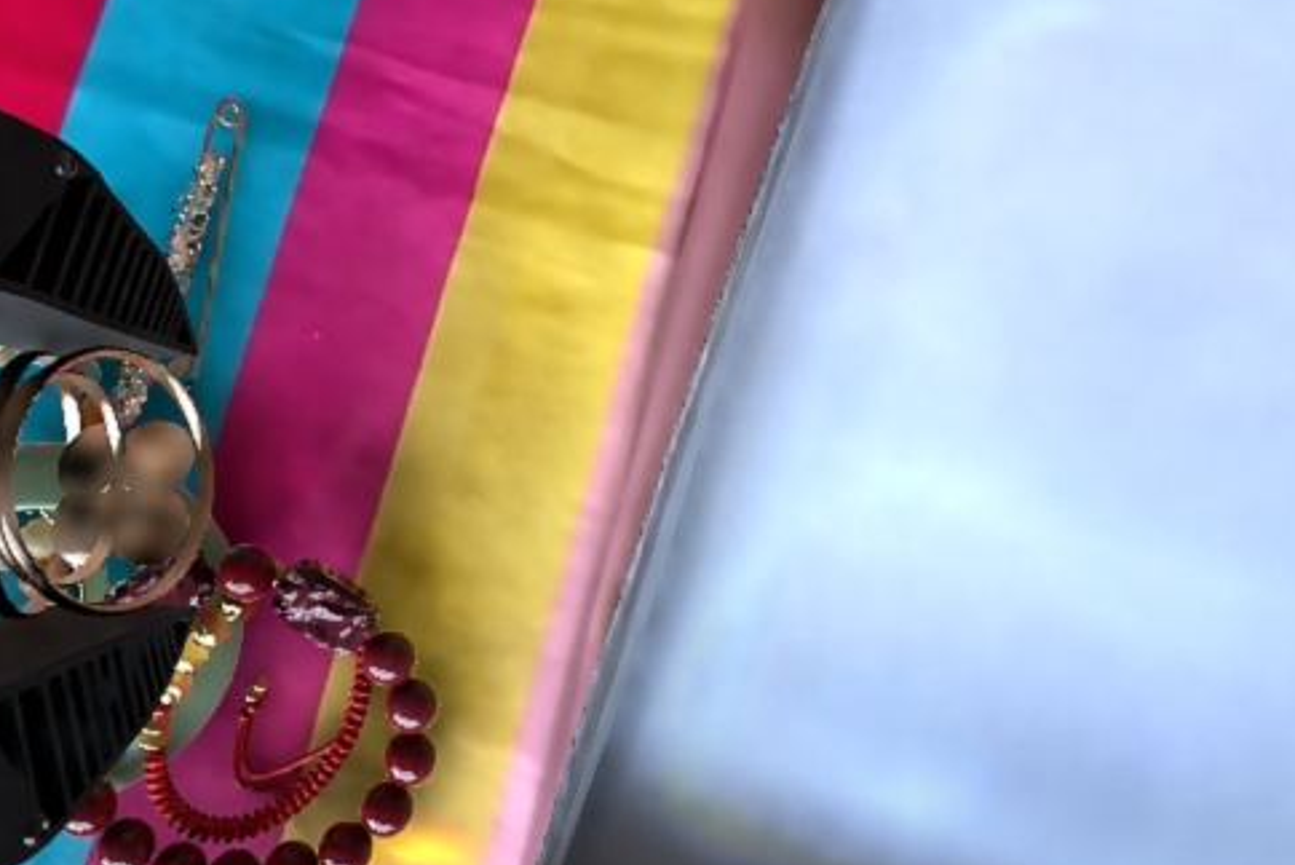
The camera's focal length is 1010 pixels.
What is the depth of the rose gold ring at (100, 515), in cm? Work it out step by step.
Actual size ≈ 4.1 cm
Edge pixels: (89, 348), (89, 615)
Apparent size = 615 - 348 = 267 px
Distance from the camera = focal length · actual size / apparent size = 1010 · 4.1 / 267 = 15.5 cm
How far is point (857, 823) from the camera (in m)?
0.221
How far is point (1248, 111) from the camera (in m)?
0.230
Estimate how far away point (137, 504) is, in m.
0.171
